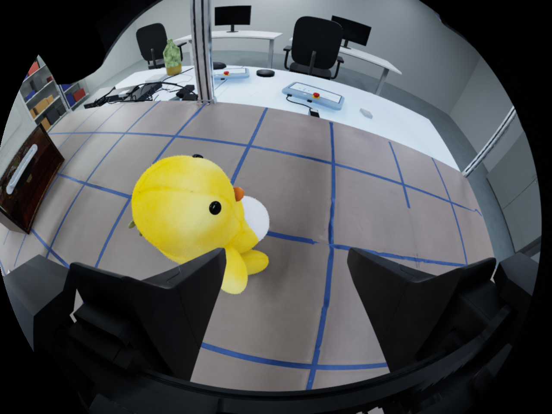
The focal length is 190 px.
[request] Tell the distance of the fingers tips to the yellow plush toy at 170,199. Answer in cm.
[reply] 11.0
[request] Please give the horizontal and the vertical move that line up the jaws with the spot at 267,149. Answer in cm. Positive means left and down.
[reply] [2.5, -7.7]
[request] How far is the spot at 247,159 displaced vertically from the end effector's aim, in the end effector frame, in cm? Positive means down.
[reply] -5.1
